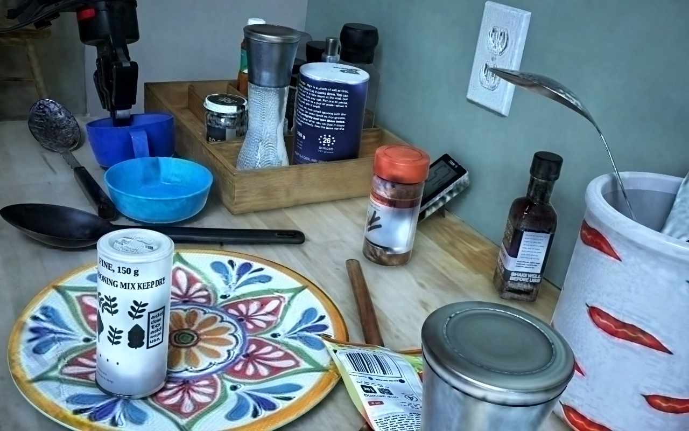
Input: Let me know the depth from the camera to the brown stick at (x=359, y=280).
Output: 26.3 inches
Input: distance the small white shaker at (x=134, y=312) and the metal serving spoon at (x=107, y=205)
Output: 11.8 inches
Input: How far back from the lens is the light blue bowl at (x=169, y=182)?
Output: 32.2 inches
